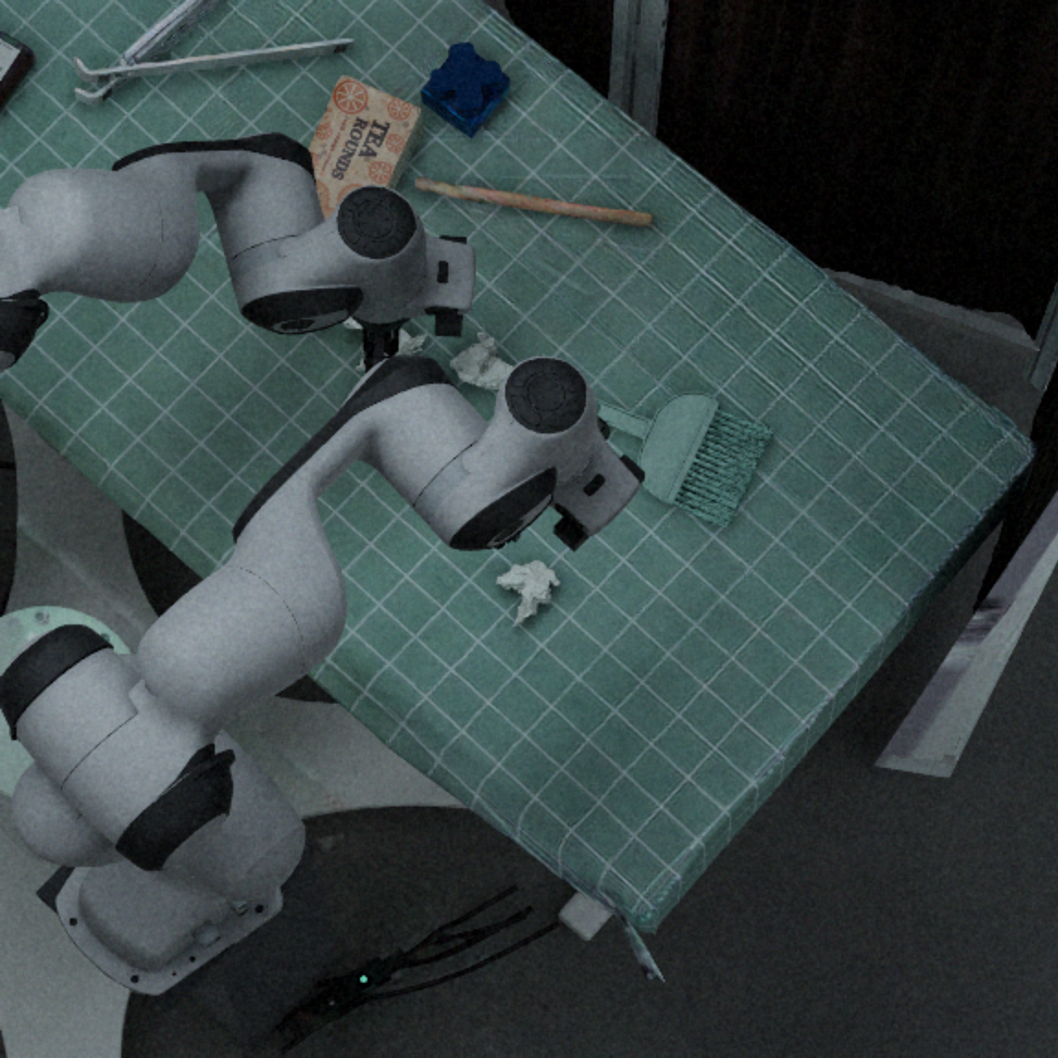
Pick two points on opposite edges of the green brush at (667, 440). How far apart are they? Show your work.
Physical size ≈ 16.5 cm
Edge pixels: (600, 408), (752, 480)
Size in the image = sqrt((752 - 600)^2 + (480 - 408)^2) = 168 px
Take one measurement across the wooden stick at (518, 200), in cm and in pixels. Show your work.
Physical size ≈ 23.6 cm
Edge pixels: (415, 183), (651, 222)
Size in the image = sqrt((651 - 415)^2 + (222 - 183)^2) = 239 px
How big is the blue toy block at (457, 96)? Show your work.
Physical size ≈ 7.4 cm
Edge pixels: (442, 117), (485, 60)
Size in the image = sqrt((485 - 442)^2 + (117 - 60)^2) = 71 px
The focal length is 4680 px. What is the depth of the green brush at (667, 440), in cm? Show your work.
Depth = focal length * physical size / size in the image = 4680 * 16.5 / 168 = 459.6 cm
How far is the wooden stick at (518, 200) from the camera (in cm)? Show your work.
Depth = focal length * physical size / size in the image = 4680 * 23.6 / 239 = 462.1 cm
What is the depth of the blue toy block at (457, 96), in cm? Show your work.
Depth = focal length * physical size / size in the image = 4680 * 7.4 / 71 = 487.8 cm
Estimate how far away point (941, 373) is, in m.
4.586
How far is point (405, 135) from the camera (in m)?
4.572
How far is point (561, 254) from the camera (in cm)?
460.3
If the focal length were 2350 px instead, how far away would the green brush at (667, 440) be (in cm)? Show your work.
Depth = focal length * physical size / size in the image = 2350 * 16.5 / 168 = 230.8 cm
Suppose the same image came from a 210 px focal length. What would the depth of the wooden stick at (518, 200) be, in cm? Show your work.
Depth = focal length * physical size / size in the image = 210 * 23.6 / 239 = 20.7 cm
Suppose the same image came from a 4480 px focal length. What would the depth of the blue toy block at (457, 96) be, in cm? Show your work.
Depth = focal length * physical size / size in the image = 4480 * 7.4 / 71 = 466.9 cm
